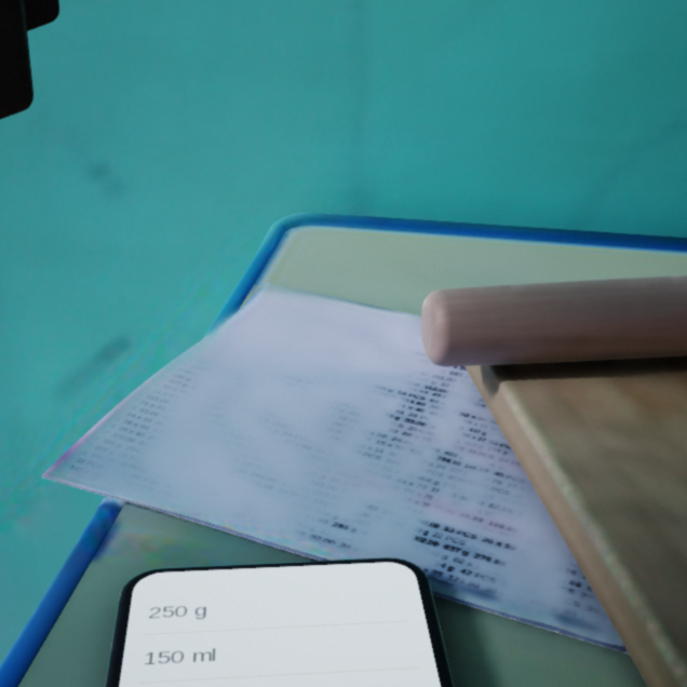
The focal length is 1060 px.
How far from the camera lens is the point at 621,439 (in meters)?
0.304

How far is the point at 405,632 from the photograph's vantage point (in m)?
0.244

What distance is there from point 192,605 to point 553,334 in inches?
5.63

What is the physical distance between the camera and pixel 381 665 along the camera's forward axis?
234mm

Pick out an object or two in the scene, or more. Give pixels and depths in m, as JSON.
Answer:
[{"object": "printed paper sheet", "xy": [287, 390], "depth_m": 0.360}]

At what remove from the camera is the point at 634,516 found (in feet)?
0.885

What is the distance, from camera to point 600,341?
0.333 meters

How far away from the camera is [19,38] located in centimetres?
19.7

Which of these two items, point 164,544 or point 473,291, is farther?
point 473,291

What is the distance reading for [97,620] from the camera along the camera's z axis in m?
0.260

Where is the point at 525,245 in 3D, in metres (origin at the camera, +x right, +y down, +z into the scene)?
(0.084, -0.045, 0.492)

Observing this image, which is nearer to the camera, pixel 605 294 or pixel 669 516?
pixel 669 516

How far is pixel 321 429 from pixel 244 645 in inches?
4.24

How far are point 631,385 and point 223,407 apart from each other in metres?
0.131

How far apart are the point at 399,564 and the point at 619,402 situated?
0.098 m

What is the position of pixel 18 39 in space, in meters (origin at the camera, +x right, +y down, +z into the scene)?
(-0.060, -0.056, 0.197)

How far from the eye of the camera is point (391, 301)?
0.433m

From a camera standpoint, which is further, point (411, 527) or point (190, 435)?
point (190, 435)
